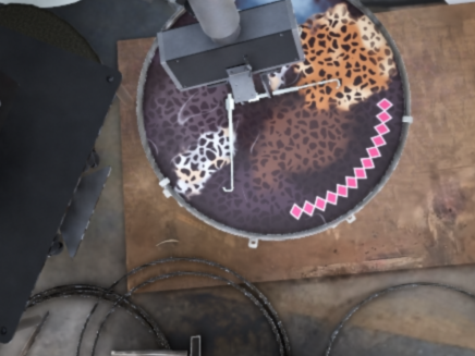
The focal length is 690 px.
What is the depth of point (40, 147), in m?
1.186
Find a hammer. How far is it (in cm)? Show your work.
Position in the image: (144, 354)
Edge pixels: (111, 353), (187, 353)
Span in the image = 187 - 111 = 76 px
True span ~ 15.8 cm
Distance = focal length * true span / span in the image = 690 * 15.8 / 76 = 143.4 cm
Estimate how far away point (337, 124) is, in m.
1.045
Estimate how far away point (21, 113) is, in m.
1.195
